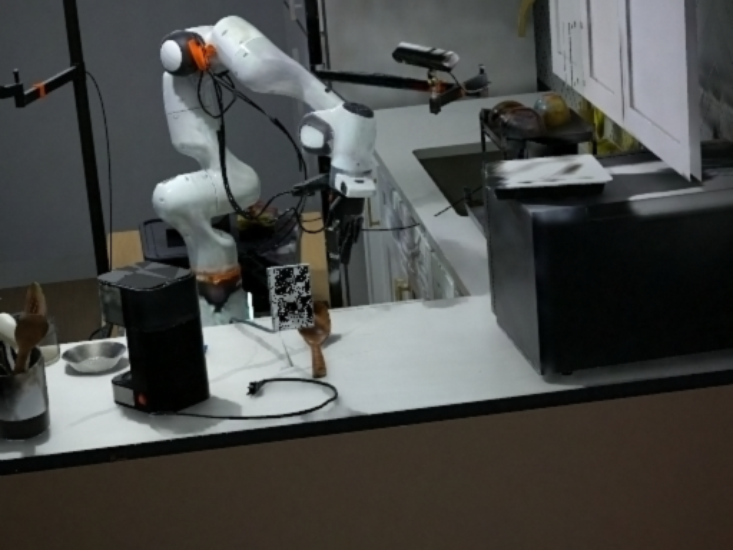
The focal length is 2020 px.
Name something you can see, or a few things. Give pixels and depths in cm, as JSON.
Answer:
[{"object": "power cord", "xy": [256, 387], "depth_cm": 389.0}, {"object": "black coffee maker", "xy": [145, 310], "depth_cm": 375.6}, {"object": "tray", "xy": [577, 179], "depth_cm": 381.3}, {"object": "dish rack", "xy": [570, 136], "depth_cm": 470.1}]

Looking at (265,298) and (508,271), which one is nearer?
(508,271)

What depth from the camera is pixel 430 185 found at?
17.430 ft

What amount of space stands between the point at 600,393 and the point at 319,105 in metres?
1.018

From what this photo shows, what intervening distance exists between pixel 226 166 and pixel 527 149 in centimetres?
70.2

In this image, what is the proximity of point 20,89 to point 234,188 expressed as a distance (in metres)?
0.524

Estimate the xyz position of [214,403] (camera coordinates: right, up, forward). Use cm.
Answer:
(-29.2, -24.6, 386.5)

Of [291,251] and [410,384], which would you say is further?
[291,251]

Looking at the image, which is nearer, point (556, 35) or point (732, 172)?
point (732, 172)

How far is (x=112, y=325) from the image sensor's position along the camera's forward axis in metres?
4.918

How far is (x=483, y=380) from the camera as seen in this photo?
3.868 meters

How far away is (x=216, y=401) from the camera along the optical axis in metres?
3.871

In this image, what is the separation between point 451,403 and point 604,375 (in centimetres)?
30.7

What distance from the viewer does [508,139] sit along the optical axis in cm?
474.2

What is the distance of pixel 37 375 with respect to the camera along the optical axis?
12.296 feet

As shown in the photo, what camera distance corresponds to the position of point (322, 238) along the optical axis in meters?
5.513

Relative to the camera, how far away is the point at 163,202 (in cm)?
452.6

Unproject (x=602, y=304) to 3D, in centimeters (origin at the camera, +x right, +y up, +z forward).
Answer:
(44.4, -5.5, 380.4)
